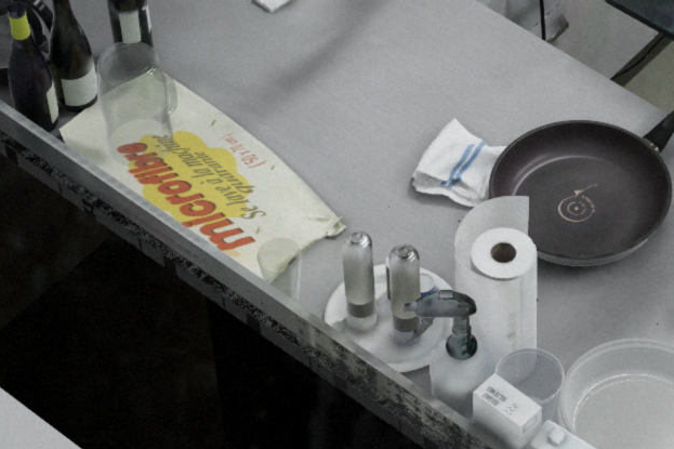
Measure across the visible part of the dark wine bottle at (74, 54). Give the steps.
True size ≈ 7.6 cm
Edge pixels: (49, 59), (91, 51)
Apparent size = √((91 - 49)² + (59 - 51)²) = 43 px
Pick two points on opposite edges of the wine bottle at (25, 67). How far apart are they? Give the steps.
True size ≈ 7.1 cm
Edge pixels: (7, 71), (47, 63)
Apparent size = √((47 - 7)² + (71 - 63)²) = 41 px
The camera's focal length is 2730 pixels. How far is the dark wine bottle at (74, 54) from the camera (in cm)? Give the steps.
Distance = focal length × true size / apparent size = 2730 × 7.6 / 43 = 482.5 cm
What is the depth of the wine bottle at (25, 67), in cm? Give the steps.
Distance = focal length × true size / apparent size = 2730 × 7.1 / 41 = 472.8 cm
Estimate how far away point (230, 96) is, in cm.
493.8
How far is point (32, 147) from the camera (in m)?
4.876
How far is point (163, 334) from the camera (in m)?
5.785
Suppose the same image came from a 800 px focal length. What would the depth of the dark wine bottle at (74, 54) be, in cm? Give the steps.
Distance = focal length × true size / apparent size = 800 × 7.6 / 43 = 141.4 cm
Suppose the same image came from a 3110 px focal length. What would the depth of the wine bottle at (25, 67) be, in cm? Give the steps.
Distance = focal length × true size / apparent size = 3110 × 7.1 / 41 = 538.6 cm
